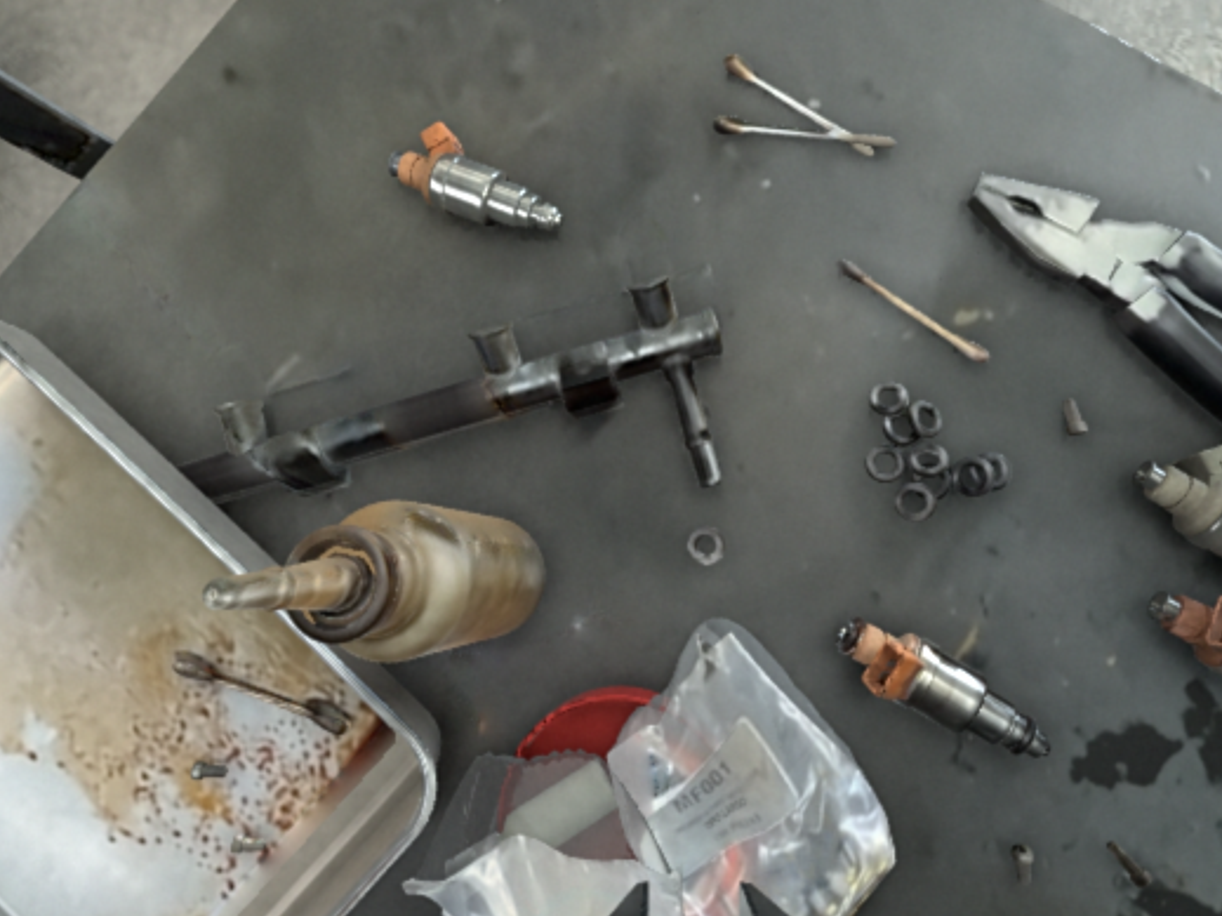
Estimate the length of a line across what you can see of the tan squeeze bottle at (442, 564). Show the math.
True span ≈ 4.2 cm
Edge pixels: (442, 508), (442, 649)
Span in the image = 649 − 508 = 141 px
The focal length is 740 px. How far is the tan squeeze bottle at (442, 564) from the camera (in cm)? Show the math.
Distance from the camera = focal length × true span ÷ span in the image = 740 × 4.2 ÷ 141 = 22.0 cm
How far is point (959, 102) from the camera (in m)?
0.297
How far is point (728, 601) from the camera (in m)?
0.284
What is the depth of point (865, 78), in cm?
30.3
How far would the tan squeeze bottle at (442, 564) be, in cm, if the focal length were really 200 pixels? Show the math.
Distance from the camera = focal length × true span ÷ span in the image = 200 × 4.2 ÷ 141 = 6.0 cm
